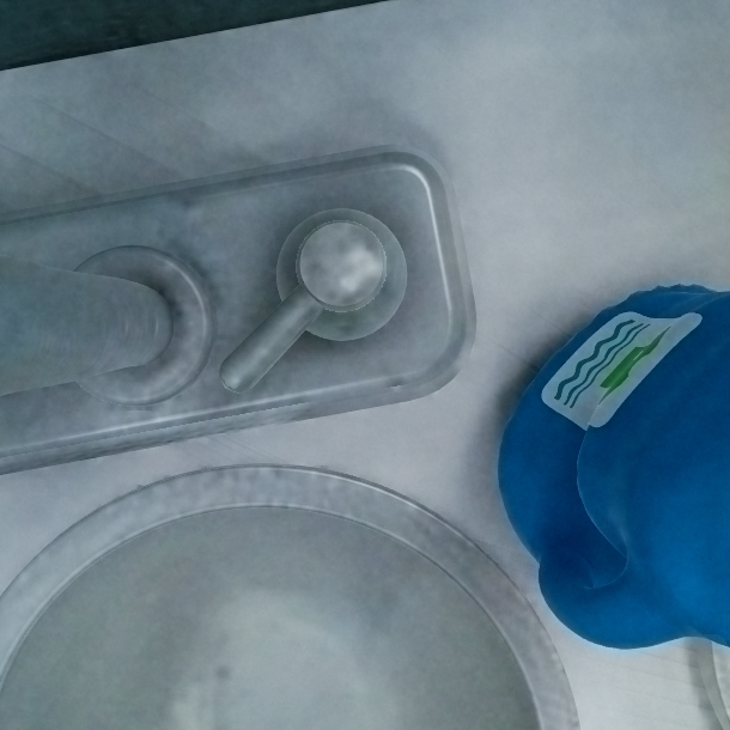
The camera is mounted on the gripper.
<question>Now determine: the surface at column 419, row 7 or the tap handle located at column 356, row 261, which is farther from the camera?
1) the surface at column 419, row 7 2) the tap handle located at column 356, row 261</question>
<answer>1)</answer>
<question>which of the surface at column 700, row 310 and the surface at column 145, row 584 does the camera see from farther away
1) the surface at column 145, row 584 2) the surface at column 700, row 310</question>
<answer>1)</answer>
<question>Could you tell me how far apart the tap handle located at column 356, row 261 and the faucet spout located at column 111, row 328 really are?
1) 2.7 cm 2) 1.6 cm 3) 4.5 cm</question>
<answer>3)</answer>
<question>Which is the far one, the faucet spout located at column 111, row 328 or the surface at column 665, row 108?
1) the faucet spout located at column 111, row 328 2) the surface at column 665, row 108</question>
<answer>2)</answer>
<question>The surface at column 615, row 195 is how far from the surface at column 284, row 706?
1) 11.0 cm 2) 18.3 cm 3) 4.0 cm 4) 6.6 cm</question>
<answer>2)</answer>
